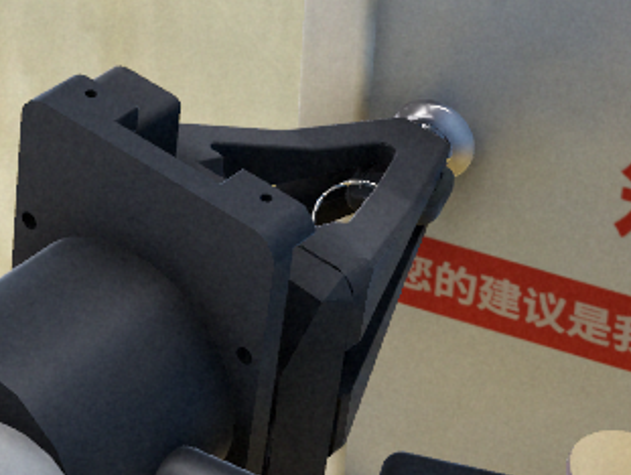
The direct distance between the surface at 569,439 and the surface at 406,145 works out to 9.4 cm.
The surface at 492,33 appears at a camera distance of 62.4 cm.
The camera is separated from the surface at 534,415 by 67.7 cm.
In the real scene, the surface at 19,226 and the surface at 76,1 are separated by 38.8 cm, point to point.
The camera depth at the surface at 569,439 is 67.7 cm.
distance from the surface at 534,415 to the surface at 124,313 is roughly 16.1 cm
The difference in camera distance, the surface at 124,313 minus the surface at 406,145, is -8.2 cm.
